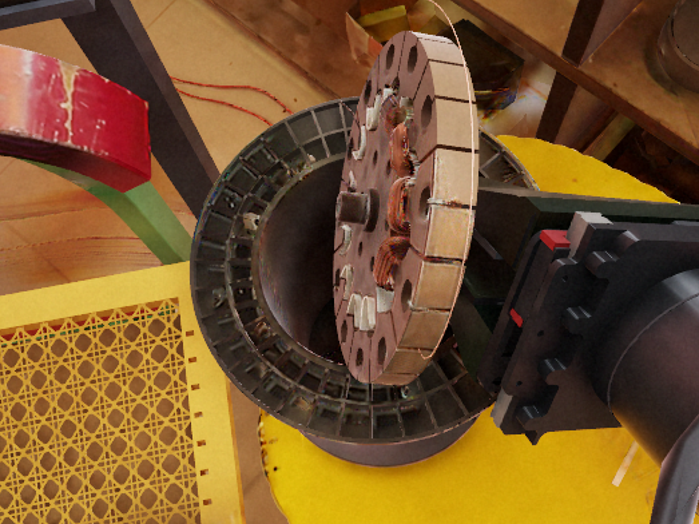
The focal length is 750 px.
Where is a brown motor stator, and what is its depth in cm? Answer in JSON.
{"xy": [425, 191], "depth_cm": 22.7}
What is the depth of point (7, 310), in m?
0.51
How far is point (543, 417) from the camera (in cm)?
24.4
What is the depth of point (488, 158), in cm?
33.7
